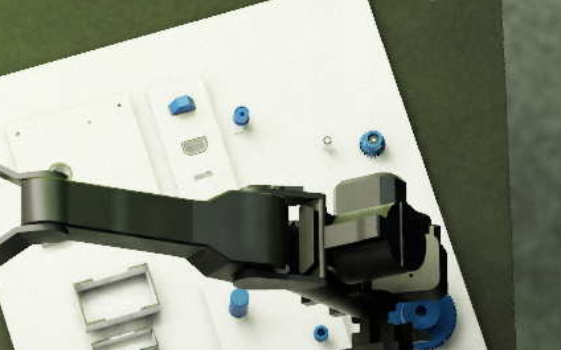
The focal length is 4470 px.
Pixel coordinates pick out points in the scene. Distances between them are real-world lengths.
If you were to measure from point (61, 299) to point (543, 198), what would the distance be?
107.2cm

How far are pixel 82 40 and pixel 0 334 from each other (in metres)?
0.274

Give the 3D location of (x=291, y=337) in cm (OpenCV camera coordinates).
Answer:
(0.9, 13.7, 376.4)

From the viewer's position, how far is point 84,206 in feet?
11.421

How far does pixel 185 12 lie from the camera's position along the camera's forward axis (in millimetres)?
3872

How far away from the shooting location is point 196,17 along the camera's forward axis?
12.698 ft

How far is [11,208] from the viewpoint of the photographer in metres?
3.803

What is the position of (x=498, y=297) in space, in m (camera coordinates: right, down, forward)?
(0.185, 0.105, 3.804)

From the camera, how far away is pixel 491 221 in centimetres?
382.5

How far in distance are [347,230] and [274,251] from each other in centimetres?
6.2

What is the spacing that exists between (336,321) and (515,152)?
101.9cm

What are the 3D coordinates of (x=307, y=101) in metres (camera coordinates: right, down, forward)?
(0.023, -0.064, 3.845)

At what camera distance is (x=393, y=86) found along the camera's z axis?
3852 mm

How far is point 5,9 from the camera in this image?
3865 mm

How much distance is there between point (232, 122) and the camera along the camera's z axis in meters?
3.834

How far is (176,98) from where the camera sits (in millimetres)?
3814
